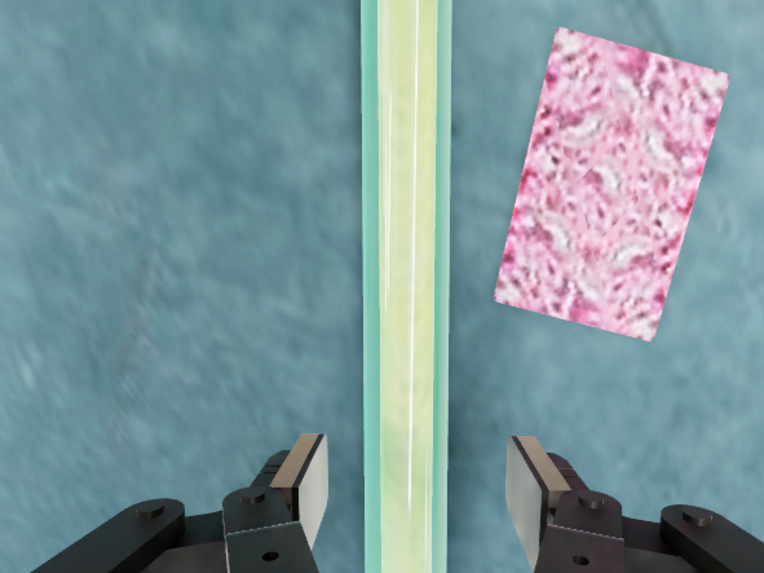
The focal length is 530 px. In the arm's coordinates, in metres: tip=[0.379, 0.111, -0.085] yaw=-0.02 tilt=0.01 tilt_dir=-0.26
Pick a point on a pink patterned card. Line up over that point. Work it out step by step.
Pink patterned card: at (615, 190)
Spot straight below the gripper: (416, 456)
Gap right in the image ≈ 0.065 m
Gap up in the image ≈ 0.080 m
Image right, in the arm's axes = (cos(yaw), sin(yaw)) = (cos(-0.02), sin(-0.02)) = (1.000, -0.020)
Image up, in the arm's axes = (-sin(yaw), cos(yaw)) = (0.020, 1.000)
Move = gap right × image right + gap up × image up = 0.065 × (1.000, -0.020) + 0.080 × (0.020, 1.000) = (0.067, 0.079) m
Target = tip + move = (0.379, 0.111) + (0.067, 0.079) = (0.446, 0.190) m
Length of the move = √(0.067² + 0.079²) = 0.104 m
Lined up before the move (within 0.02 m)? 0.104 ≥ 0.02, so no
